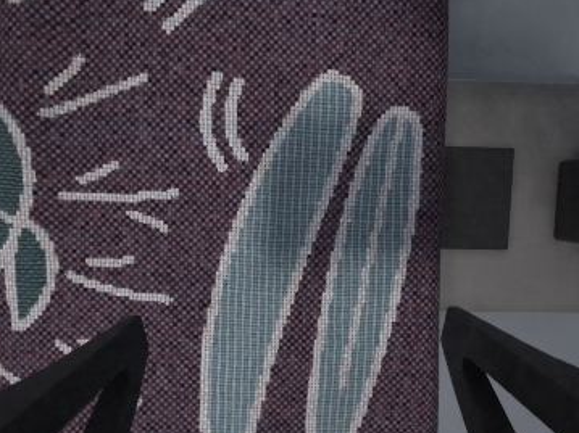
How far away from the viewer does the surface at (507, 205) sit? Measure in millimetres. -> about 752 mm
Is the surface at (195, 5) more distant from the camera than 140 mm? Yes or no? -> yes
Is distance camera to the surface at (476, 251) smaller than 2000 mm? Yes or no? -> yes
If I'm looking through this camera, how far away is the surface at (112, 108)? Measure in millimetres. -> about 212 mm
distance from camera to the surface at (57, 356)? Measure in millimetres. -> about 218 mm
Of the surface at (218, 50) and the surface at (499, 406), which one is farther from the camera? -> the surface at (218, 50)
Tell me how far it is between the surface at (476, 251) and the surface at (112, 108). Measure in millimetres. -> about 732 mm
